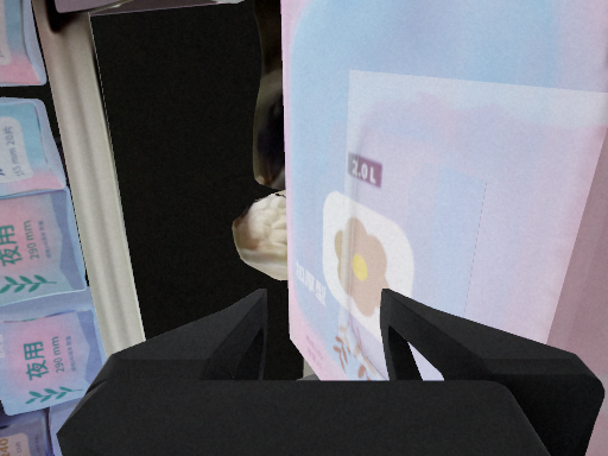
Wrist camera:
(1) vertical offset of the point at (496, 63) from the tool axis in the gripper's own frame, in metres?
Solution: up: 0.081 m
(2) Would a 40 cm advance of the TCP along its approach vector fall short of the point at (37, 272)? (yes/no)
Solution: no
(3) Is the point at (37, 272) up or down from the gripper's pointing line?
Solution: down
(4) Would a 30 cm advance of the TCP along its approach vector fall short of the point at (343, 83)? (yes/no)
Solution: no
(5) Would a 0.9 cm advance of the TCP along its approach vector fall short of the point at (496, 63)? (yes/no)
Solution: yes
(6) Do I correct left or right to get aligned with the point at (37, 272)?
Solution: left
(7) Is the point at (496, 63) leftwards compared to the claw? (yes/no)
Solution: no
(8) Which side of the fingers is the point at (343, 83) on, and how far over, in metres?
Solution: right: 0.014 m
